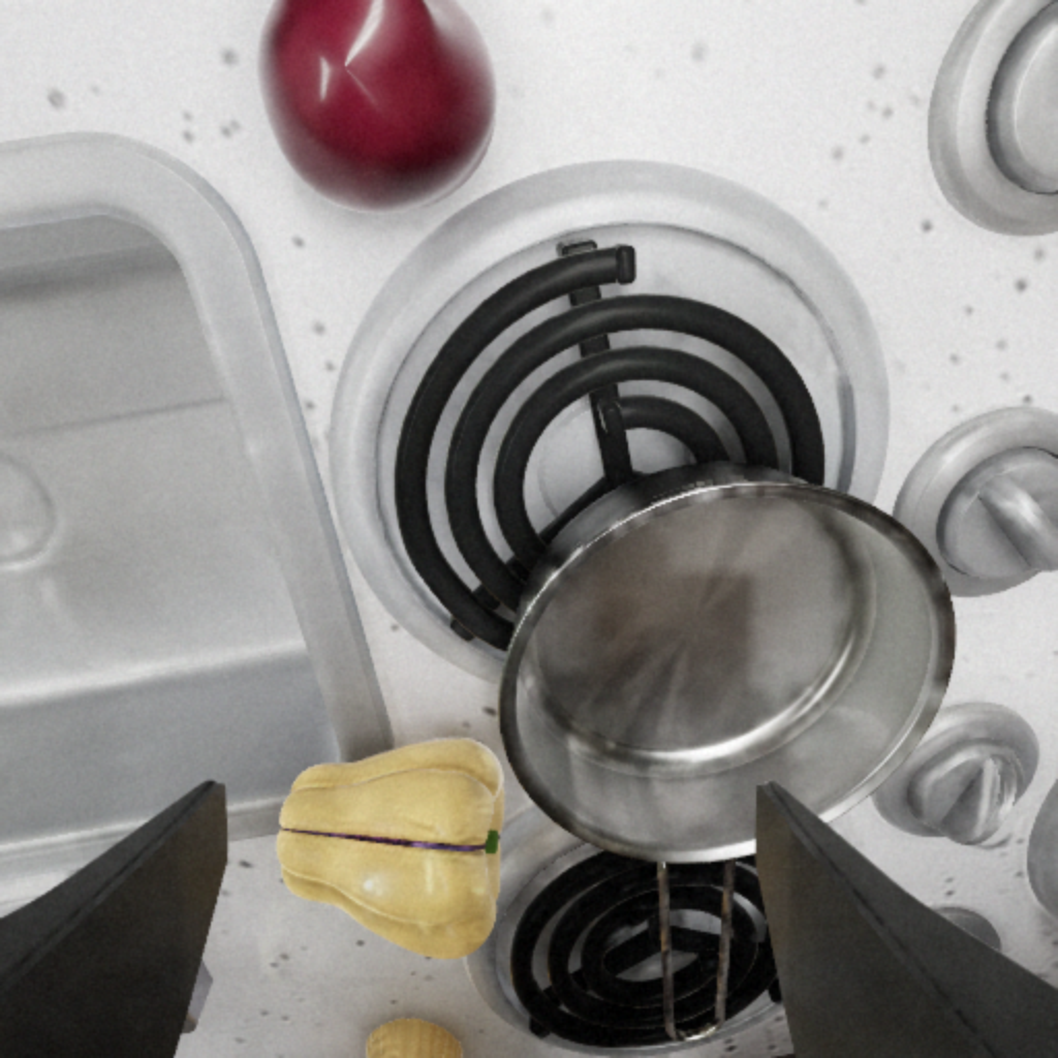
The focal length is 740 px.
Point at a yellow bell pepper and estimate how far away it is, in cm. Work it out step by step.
Location: (420, 813)
Endpoints: (276, 848), (499, 848)
Size in pixels = 499 - 276 = 223 px
Actual size: about 5.5 cm
Distance = focal length * actual size / size in pixels = 740 * 5.5 / 223 = 18.3 cm
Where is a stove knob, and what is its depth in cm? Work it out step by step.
Location: (974, 798)
Endpoints: (931, 826), (1009, 748)
Size in pixels = sqrt((1009 - 931)^2 + (826 - 748)^2) = 110 px
Actual size: about 3.4 cm
Distance = focal length * actual size / size in pixels = 740 * 3.4 / 110 = 22.9 cm
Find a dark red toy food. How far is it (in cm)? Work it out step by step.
Location: (339, 118)
Endpoints: (264, 107), (495, 107)
Size in pixels = 495 - 264 = 231 px
Actual size: about 3.8 cm
Distance = focal length * actual size / size in pixels = 740 * 3.8 / 231 = 12.2 cm
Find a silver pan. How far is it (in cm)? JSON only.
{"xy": [674, 598], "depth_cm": 17.7}
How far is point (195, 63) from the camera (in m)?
0.140
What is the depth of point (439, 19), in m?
0.113
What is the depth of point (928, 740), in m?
0.225
